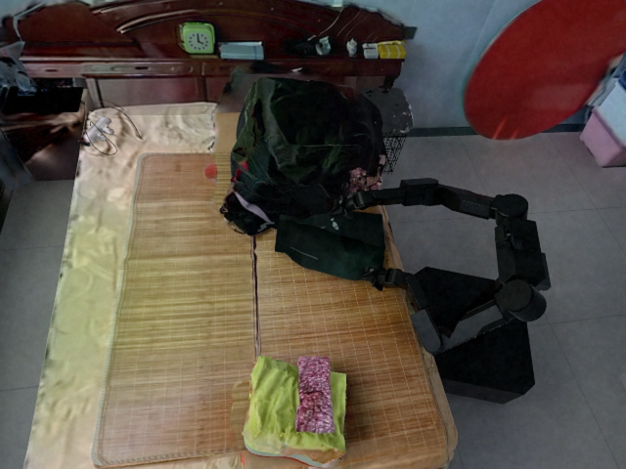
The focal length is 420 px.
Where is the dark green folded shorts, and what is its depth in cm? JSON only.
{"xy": [348, 247], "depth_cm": 201.6}
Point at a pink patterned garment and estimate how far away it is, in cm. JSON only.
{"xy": [314, 399], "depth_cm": 148.6}
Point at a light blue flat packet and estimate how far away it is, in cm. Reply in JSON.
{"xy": [231, 49], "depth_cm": 228.3}
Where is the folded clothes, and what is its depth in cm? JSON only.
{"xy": [307, 459], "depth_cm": 146.8}
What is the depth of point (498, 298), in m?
1.503
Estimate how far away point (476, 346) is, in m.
2.097
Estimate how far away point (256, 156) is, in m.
1.944
